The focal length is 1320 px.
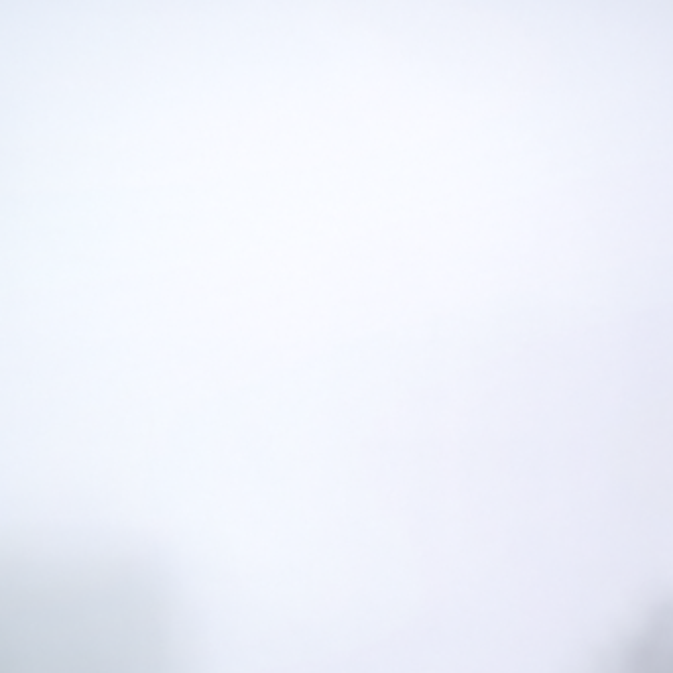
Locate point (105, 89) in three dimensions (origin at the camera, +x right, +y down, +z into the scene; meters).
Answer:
(-0.028, -0.030, 0.165)

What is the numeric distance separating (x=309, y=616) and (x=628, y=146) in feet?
0.225

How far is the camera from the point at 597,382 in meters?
0.155

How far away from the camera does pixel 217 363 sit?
156 mm

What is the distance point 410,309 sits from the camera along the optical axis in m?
0.157

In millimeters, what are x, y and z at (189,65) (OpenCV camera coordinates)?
(-18, -33, 166)

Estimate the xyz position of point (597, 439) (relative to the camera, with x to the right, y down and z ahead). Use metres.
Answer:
(0.030, 0.012, 0.153)

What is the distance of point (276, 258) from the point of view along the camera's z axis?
0.159 m

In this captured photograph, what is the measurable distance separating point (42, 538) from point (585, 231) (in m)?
0.074

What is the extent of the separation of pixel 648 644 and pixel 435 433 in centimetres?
3.4

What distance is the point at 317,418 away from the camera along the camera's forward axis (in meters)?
0.154

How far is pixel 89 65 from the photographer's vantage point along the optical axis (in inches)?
6.53

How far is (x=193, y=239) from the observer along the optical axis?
16.0 centimetres

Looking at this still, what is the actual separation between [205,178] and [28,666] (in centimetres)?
6.1

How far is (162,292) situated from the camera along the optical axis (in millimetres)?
158

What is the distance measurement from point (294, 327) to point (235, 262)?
11mm

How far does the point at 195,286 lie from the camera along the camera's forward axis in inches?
6.24

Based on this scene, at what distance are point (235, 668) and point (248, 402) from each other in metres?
0.031
